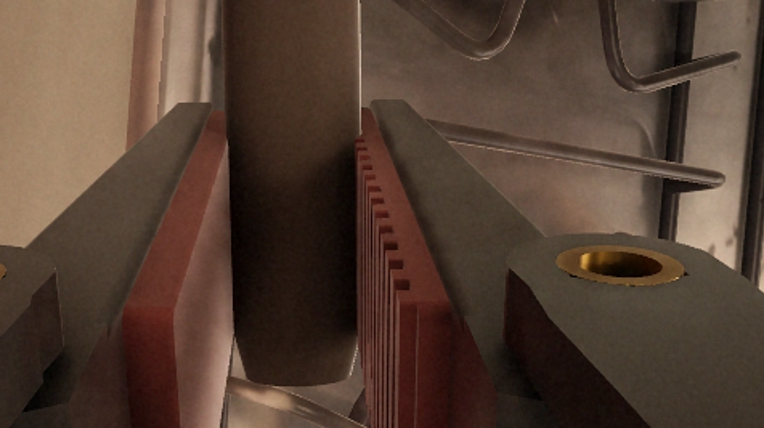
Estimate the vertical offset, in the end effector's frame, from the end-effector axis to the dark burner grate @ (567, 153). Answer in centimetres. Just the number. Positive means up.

-3.9

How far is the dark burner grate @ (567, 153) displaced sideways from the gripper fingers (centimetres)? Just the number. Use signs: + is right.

9.0

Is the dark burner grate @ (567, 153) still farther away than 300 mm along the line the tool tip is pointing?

No.

